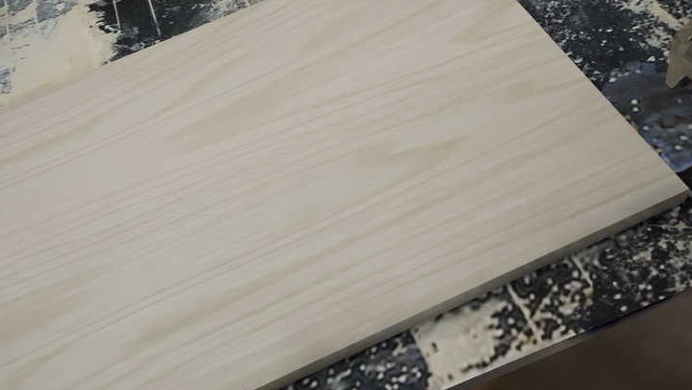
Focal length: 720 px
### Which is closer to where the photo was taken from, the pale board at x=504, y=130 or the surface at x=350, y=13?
The pale board at x=504, y=130

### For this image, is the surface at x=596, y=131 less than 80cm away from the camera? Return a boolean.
True

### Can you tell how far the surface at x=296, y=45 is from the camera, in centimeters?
66.0cm

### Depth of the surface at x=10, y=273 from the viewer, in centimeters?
56.2cm

